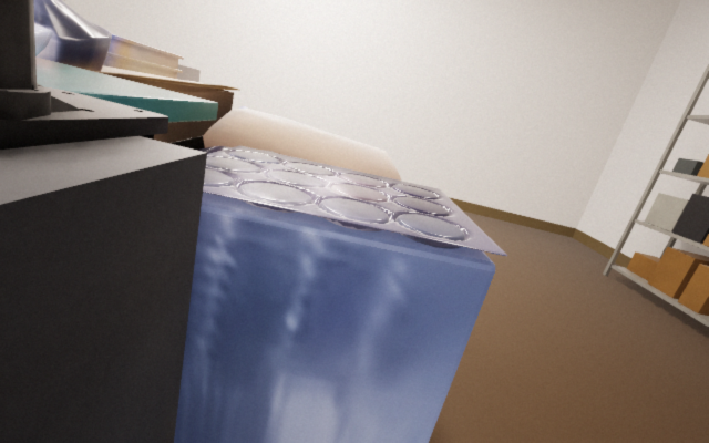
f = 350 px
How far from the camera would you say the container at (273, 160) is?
44.0 centimetres
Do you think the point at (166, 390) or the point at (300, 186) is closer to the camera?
the point at (166, 390)
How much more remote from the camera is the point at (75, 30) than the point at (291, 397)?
25.1 centimetres
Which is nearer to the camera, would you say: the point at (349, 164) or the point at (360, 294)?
the point at (360, 294)
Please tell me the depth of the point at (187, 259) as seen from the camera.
19.3 centimetres
